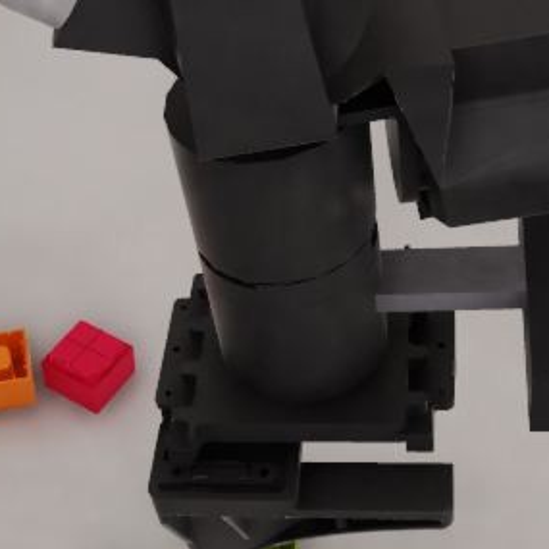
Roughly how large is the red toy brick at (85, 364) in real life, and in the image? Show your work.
Physical size ≈ 3.9 cm
Endpoints: (53, 347), (122, 384)
Size in the image = √((122 - 53)² + (384 - 347)²) = 78 px
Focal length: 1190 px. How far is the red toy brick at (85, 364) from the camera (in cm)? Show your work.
Distance = focal length × physical size / size in the image = 1190 × 3.9 / 78 = 59.5 cm
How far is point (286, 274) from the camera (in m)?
0.344
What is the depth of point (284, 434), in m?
0.389
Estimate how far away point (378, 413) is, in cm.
38.0
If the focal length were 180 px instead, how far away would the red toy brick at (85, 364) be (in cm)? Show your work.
Distance = focal length × physical size / size in the image = 180 × 3.9 / 78 = 9.0 cm
